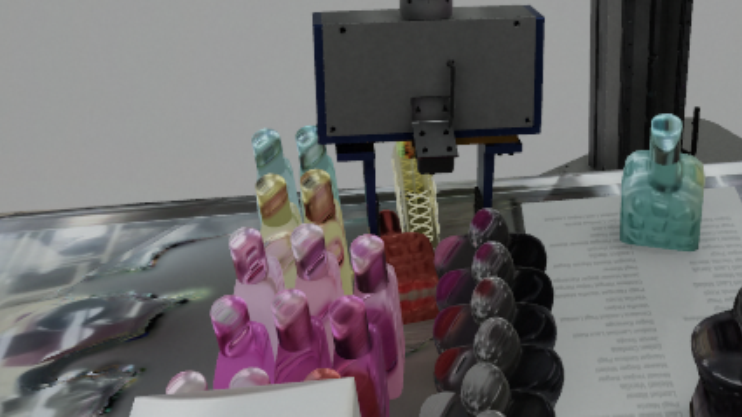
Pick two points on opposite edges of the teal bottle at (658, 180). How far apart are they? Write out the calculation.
Real span ~ 5.8 cm
Opposite edges: (621, 177), (703, 184)
Span in the image = sqrt((703 - 621)**2 + (184 - 177)**2) = 82 px
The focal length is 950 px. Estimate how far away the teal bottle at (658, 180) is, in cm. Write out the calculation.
Distance = focal length * real span / span in the image = 950 * 5.8 / 82 = 67.2 cm
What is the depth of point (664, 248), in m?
0.733
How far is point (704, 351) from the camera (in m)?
0.549
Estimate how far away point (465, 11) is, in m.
0.654
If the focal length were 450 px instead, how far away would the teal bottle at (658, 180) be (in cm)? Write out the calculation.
Distance = focal length * real span / span in the image = 450 * 5.8 / 82 = 31.8 cm
